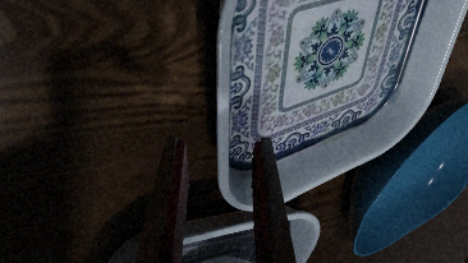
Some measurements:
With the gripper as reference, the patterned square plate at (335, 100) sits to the right.
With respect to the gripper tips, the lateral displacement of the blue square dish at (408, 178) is 155 millimetres to the right.
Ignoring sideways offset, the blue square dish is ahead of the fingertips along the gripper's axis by 139 millimetres.
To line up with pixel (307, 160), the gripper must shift right.
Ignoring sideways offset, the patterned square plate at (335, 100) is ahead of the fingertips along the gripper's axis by 83 millimetres.
